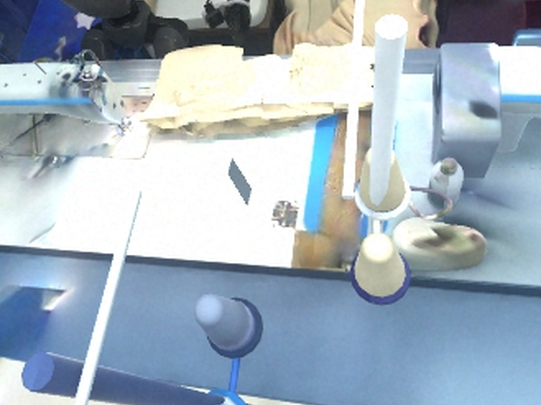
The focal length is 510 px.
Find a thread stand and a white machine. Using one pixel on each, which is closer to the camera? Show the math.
Thread stand: pixel (380, 175), depth ≈ 60.6 cm
White machine: pixel (0, 101), depth ≈ 111.2 cm
Comparison: 60.6 < 111.2
Closer: thread stand
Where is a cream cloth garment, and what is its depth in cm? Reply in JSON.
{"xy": [239, 106], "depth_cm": 110.2}
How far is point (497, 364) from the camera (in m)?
0.88
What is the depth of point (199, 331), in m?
1.03
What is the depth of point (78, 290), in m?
1.14
